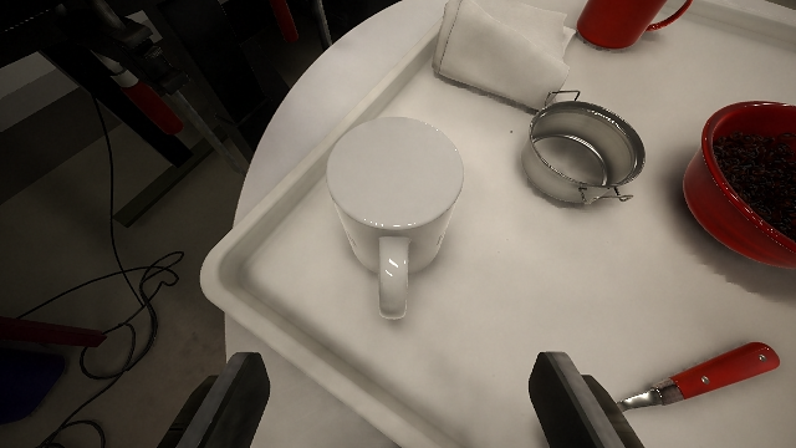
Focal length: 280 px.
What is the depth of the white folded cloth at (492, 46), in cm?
28.4
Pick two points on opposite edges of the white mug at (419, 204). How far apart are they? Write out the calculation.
Physical span ≈ 7.9 cm
Endpoints: (347, 234), (462, 187)
Span in pixels = √((462 - 347)² + (234 - 187)²) = 124 px
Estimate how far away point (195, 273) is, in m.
0.986
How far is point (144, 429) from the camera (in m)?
0.787
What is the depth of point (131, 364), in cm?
84.7
